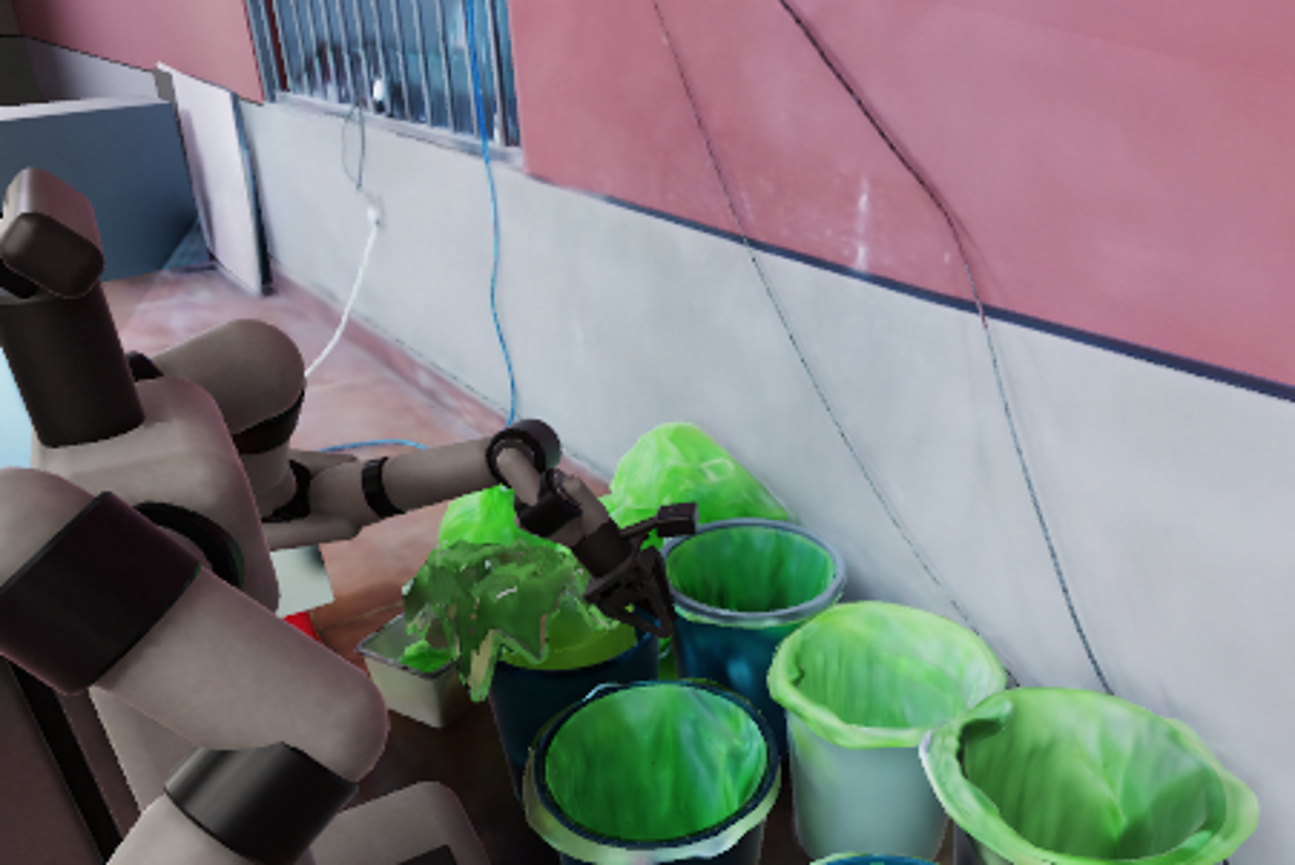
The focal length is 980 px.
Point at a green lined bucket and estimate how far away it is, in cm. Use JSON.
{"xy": [664, 768], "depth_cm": 116.3}
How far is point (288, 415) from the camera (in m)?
0.835
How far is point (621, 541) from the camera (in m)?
1.037
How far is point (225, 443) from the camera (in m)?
0.626
